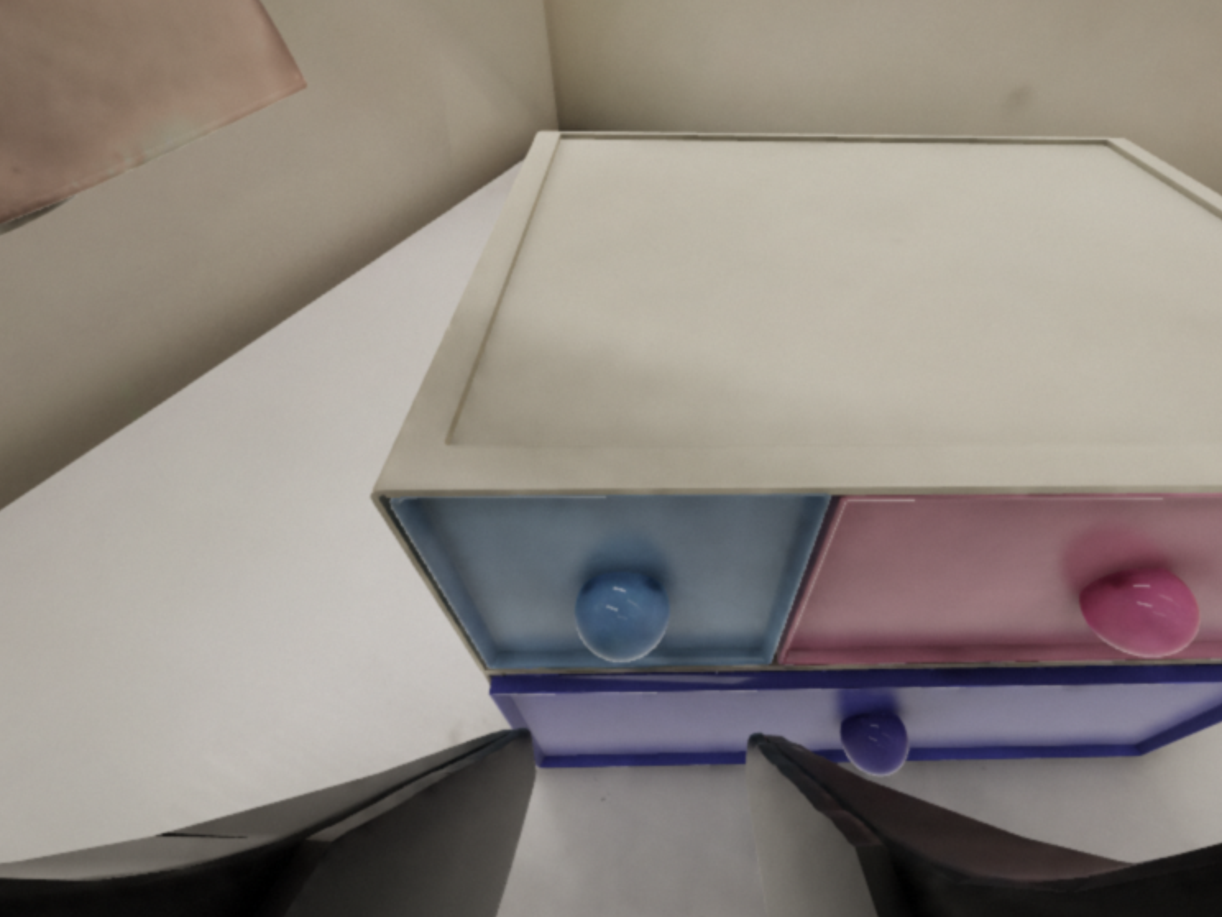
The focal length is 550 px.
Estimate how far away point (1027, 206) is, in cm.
17.3
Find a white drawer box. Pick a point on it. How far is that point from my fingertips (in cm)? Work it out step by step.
Where the fingertips would meet: at (638, 720), depth: about 9.9 cm
White drawer box: at (1022, 368), depth: about 11.6 cm
Forward = object depth - fingertip depth = 11.6 - 9.9 = 1.7 cm
Right of the fingertips: about 8.0 cm
Down from the fingertips: about -6.5 cm
Distance = sqrt(forward^2 + right^2 + down^2) = sqrt(1.7^2 + 8.0^2 + (-6.5)^2) = 10.4 cm
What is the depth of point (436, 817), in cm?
6.4
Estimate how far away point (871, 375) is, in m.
0.11
